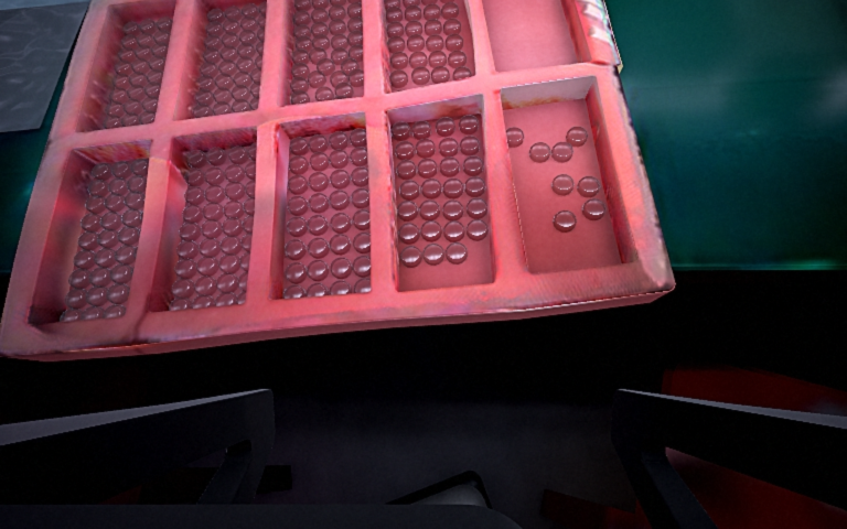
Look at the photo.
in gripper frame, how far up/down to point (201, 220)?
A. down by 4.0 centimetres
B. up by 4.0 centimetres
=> B
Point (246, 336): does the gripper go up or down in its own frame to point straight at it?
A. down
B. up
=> A
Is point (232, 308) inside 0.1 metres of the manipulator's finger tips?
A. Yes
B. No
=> B
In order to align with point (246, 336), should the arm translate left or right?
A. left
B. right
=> A
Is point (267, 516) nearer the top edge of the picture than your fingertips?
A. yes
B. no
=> B
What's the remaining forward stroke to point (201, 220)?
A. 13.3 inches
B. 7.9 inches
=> B
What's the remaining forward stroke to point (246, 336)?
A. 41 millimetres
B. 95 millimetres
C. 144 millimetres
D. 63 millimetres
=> C
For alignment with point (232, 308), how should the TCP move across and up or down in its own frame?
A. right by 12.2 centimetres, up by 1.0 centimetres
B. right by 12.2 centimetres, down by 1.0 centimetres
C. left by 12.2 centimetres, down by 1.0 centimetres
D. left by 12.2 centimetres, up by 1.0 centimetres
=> C
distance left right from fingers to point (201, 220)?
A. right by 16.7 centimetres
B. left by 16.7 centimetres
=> B
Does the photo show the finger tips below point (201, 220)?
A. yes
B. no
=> A
